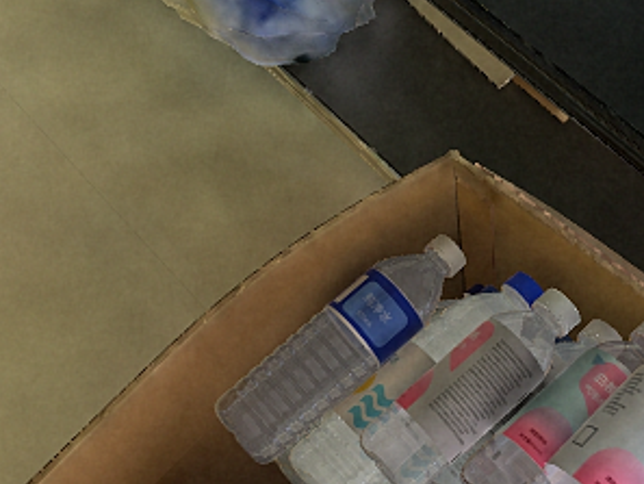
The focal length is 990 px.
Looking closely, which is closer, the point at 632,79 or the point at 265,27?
the point at 632,79

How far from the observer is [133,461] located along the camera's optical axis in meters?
0.706

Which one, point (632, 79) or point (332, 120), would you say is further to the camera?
point (332, 120)

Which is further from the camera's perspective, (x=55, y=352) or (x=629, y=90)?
(x=55, y=352)

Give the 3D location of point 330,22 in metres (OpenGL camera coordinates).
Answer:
(0.011, 0.253, -1.156)

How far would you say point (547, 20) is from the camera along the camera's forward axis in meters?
0.764

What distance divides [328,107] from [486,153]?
0.657ft

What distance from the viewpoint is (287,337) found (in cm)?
76.2

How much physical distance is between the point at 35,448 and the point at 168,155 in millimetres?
404

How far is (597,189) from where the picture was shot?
1100mm

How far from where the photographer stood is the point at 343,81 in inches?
47.65

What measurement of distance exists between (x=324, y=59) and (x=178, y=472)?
62.6 cm

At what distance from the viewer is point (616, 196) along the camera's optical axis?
109.4 cm

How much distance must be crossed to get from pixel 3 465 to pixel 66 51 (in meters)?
0.582

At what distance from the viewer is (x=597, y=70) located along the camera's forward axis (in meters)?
0.737

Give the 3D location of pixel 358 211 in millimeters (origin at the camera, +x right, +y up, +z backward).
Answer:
(27, 22, -707)

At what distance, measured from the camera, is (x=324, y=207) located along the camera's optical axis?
1232 mm
